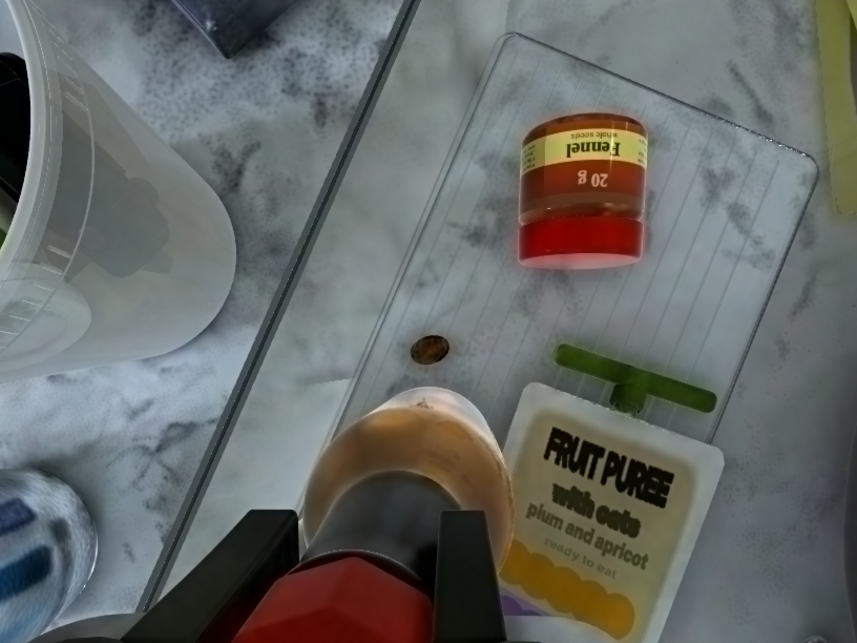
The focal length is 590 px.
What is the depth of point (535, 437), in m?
0.226
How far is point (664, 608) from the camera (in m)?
0.215
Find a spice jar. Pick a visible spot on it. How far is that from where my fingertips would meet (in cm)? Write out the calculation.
Where the fingertips would meet: pixel (371, 573), depth ≈ 9.1 cm
Spice jar: pixel (584, 162), depth ≈ 19.7 cm
Forward = object depth − fingertip depth = 19.7 − 9.1 = 10.6 cm
Right of the fingertips ≈ 5.6 cm
Down from the fingertips ≈ -9.4 cm
Straight-line distance = √(forward² + right² + down²) = √(10.6² + 5.6² + (-9.4)²) = 15.2 cm
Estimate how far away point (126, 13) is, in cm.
25.0
